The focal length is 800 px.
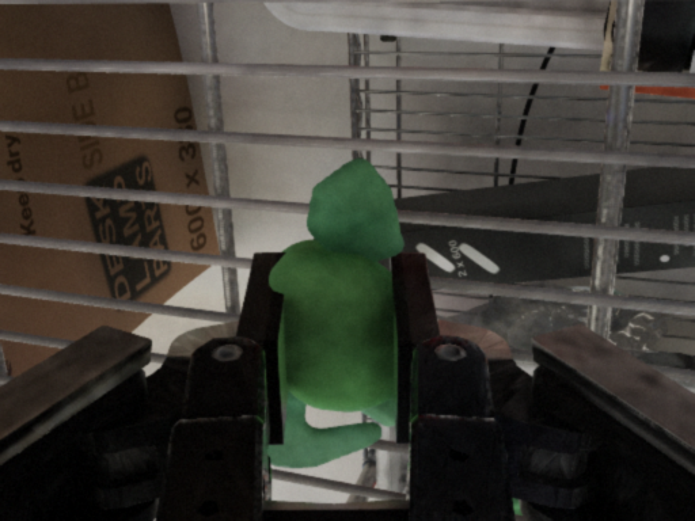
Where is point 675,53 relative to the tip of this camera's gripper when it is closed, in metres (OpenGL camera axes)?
(0.210, 0.139, -0.337)

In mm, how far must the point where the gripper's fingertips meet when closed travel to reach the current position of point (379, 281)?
21

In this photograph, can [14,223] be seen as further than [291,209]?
Yes

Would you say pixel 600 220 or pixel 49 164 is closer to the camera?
pixel 600 220

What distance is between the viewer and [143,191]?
25.6 cm

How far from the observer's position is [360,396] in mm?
154

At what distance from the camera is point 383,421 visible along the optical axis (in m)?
0.171

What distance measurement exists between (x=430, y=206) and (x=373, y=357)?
0.642m

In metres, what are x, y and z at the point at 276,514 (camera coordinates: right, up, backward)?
(-0.009, -0.031, -0.099)

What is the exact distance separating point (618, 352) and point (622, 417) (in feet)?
0.044

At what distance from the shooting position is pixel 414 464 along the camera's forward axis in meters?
0.097

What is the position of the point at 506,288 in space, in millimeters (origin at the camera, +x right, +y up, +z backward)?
(45, -8, -228)

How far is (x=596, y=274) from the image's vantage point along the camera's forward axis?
22.1 centimetres

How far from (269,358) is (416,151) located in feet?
0.337

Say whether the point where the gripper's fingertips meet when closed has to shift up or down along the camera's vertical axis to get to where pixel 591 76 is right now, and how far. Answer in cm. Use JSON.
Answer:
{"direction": "up", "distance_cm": 5.3}

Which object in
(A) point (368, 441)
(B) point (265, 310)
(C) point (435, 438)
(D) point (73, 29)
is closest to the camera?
(C) point (435, 438)

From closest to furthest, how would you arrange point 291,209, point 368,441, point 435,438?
point 435,438 < point 368,441 < point 291,209

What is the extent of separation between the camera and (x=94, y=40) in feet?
2.916

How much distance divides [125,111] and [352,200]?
83.8 centimetres

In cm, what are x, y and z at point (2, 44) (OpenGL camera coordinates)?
(-33.3, 20.9, -77.5)

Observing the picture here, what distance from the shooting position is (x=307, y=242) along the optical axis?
169mm

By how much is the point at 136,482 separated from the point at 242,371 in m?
0.024

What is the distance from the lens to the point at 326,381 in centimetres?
15.1

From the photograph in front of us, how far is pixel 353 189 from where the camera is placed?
14.9 centimetres

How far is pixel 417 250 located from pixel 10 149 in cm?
40.3

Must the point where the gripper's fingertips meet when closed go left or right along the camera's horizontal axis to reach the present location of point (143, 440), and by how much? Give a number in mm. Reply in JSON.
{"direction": "left", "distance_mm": 29}

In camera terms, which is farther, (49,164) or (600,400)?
(49,164)
